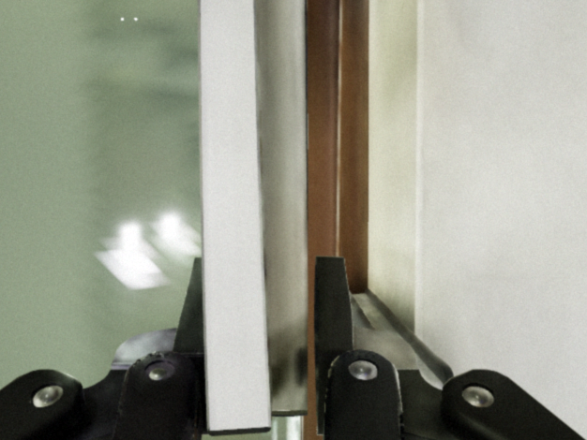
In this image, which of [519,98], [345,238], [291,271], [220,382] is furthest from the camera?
[345,238]

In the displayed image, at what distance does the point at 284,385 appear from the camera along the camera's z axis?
5.04 inches

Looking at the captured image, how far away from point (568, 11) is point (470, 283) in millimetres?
120

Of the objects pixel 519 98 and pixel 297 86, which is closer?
pixel 297 86

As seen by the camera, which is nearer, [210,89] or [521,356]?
[210,89]

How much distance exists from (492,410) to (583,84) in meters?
0.200

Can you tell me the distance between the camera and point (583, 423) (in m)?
0.260

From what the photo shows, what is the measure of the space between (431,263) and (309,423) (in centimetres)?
24.5

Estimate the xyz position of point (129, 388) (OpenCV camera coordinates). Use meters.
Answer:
(-0.027, 0.028, 0.101)

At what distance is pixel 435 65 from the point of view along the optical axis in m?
0.254

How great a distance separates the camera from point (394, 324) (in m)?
0.286

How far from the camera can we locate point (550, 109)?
254 mm

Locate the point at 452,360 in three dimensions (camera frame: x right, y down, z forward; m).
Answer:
(0.067, 0.060, 0.258)

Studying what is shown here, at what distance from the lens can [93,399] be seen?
107 millimetres

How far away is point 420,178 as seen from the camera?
0.839 ft

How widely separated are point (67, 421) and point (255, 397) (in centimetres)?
3.0

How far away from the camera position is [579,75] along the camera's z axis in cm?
25.4
